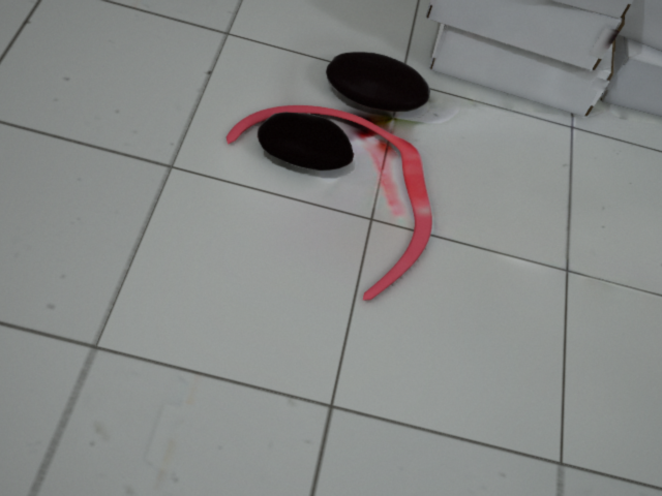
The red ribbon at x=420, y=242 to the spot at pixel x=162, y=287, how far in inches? 14.7 inches
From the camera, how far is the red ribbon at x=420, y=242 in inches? 46.0 inches
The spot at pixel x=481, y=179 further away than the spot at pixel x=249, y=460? yes
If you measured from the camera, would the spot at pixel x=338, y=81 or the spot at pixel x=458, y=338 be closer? the spot at pixel x=458, y=338
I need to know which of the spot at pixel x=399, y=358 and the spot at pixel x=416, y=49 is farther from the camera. the spot at pixel x=416, y=49
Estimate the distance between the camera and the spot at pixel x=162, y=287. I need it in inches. 42.2 inches
